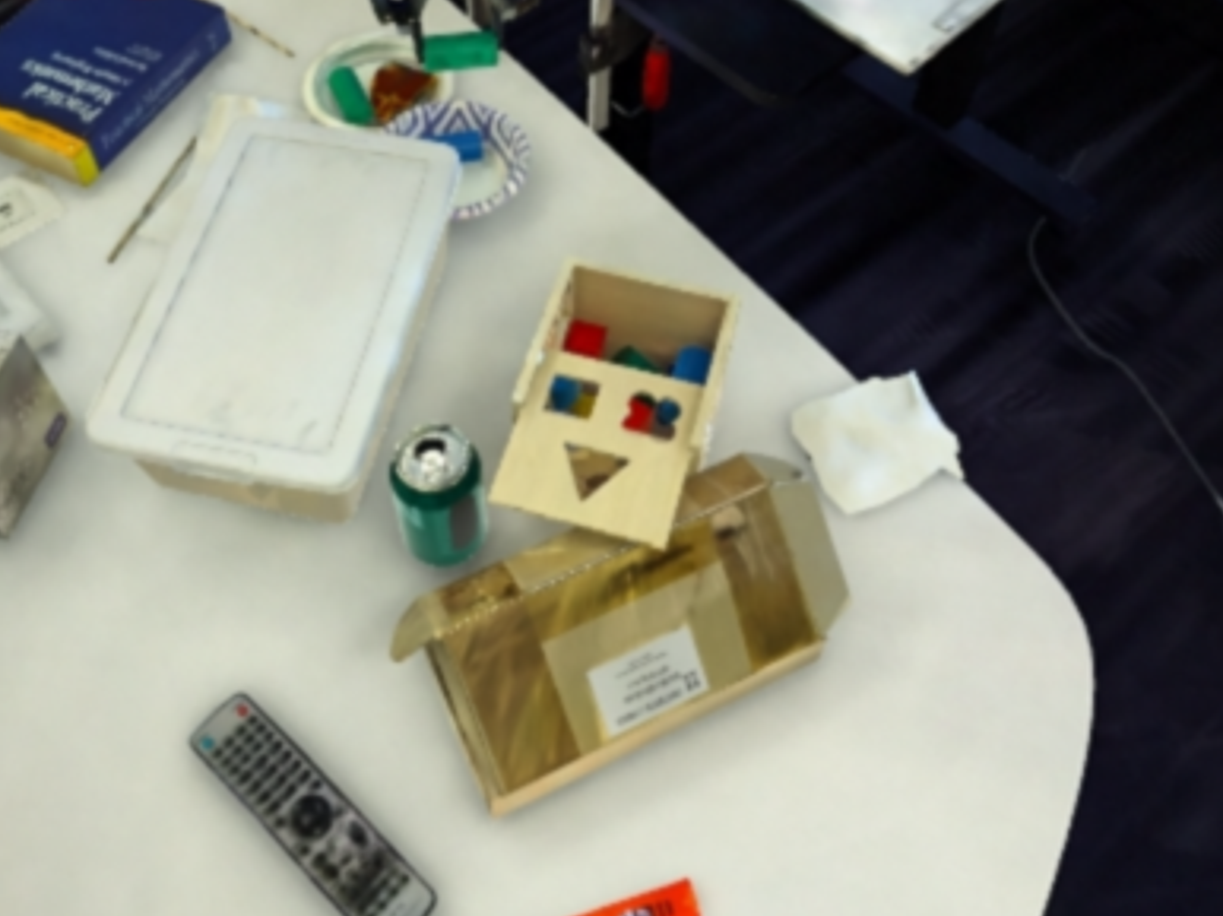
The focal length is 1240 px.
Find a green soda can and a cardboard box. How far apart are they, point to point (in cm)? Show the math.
Green soda can: at (419, 470), depth ≈ 86.8 cm
Cardboard box: at (527, 654), depth ≈ 80.5 cm
Difference across the image ≈ 13.5 cm
Depth difference = 86.8 - 80.5 = 6.3 cm
Straight-line distance = √(difference across the image² + depth difference²) = √(13.5² + 6.3²) = 14.9 cm
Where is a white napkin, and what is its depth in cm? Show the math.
Location: (866, 435)
Edge pixels: (812, 462), (940, 420)
Size in pixels = √((940 - 812)² + (462 - 420)²) = 135 px
True size ≈ 11.2 cm
Distance = focal length × true size / size in pixels = 1240 × 11.2 / 135 = 102.9 cm
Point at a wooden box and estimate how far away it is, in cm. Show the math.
Location: (584, 483)
Edge pixels: (520, 376), (712, 424)
Size in pixels = √((712 - 520)² + (424 - 376)²) = 198 px
True size ≈ 14.0 cm
Distance = focal length × true size / size in pixels = 1240 × 14.0 / 198 = 87.7 cm
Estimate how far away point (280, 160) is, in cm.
103.6
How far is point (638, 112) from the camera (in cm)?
140.6
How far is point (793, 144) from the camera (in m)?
2.25
